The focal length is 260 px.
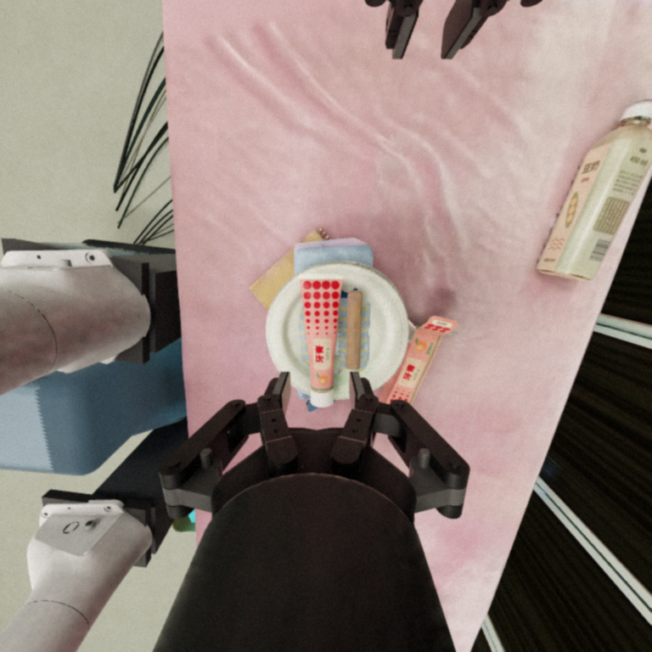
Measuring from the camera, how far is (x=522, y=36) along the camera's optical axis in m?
0.339

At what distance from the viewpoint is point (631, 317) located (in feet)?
2.502

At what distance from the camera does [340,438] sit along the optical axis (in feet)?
0.395

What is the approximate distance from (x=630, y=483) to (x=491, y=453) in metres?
0.517

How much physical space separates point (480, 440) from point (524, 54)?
60.6 centimetres

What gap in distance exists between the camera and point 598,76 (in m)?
0.352

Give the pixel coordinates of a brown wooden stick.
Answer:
(351,295)

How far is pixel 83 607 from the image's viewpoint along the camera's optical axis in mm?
428

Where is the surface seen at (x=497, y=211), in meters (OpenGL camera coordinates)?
(0.259, 0.173, -0.398)

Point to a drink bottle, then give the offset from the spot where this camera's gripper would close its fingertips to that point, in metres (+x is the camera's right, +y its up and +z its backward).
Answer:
[609,171], offset (0.367, 0.243, -0.128)

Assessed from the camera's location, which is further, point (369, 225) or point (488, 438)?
point (488, 438)

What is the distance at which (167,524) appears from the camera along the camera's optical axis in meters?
0.637

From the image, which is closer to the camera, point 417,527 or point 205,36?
point 205,36

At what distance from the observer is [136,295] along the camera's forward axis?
40.6 centimetres

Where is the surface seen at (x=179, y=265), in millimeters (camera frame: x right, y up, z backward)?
(-232, 96, -417)

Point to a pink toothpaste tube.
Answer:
(312,287)

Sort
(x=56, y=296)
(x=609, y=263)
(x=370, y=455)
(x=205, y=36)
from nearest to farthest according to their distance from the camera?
(x=370, y=455) < (x=56, y=296) < (x=205, y=36) < (x=609, y=263)

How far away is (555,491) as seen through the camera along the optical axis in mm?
853

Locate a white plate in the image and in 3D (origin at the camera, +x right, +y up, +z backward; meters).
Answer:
(385,363), at (0.077, -0.049, -0.343)

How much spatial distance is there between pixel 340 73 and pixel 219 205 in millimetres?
239

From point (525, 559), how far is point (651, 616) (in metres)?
0.342
